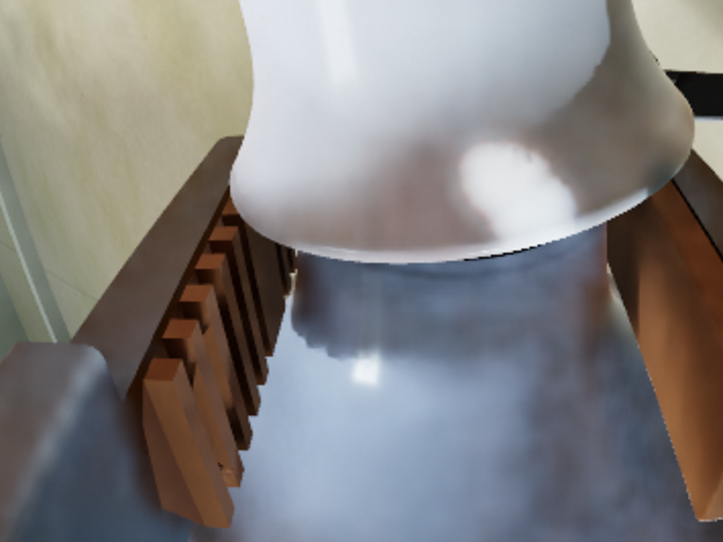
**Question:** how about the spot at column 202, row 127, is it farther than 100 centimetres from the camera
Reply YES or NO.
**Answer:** YES

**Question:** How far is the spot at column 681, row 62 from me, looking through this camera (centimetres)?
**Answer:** 68 centimetres

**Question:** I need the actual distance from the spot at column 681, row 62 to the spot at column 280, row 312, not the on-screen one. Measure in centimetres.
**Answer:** 75 centimetres

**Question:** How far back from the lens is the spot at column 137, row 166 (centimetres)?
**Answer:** 149 centimetres

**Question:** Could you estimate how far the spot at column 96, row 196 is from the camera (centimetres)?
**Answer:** 169 centimetres

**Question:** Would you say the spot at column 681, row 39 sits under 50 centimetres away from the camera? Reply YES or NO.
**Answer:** NO

